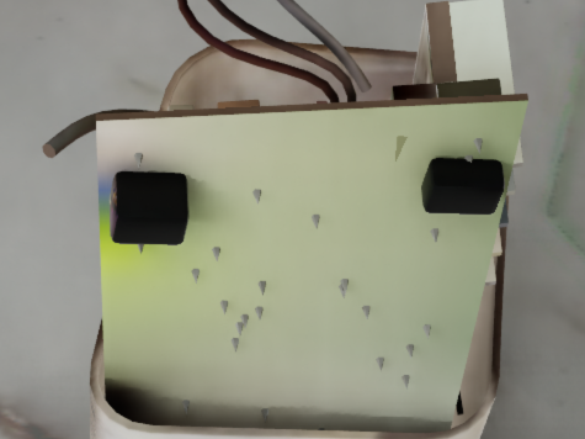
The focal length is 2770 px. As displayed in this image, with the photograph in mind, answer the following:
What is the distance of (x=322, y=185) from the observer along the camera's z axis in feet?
1.680

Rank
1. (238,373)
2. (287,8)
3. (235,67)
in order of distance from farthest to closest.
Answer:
(235,67)
(238,373)
(287,8)

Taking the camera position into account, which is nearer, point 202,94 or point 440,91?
point 440,91

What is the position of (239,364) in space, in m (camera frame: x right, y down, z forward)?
(-0.011, 0.030, 0.568)

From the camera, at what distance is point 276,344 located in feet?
1.841

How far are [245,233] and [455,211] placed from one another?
0.143 ft

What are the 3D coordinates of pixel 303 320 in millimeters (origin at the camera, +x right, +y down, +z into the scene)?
(2, 20, 553)

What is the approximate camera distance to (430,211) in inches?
19.92

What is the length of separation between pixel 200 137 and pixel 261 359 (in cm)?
8.1

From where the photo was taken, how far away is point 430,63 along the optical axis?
0.524m

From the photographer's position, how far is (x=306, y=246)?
20.85 inches

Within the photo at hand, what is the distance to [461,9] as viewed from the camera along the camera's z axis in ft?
1.733

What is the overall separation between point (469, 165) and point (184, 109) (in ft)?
0.173

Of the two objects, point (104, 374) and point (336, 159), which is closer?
point (336, 159)

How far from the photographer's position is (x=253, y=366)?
1.866 feet

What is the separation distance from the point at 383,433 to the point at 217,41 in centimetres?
11.7

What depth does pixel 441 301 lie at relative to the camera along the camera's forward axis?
547mm
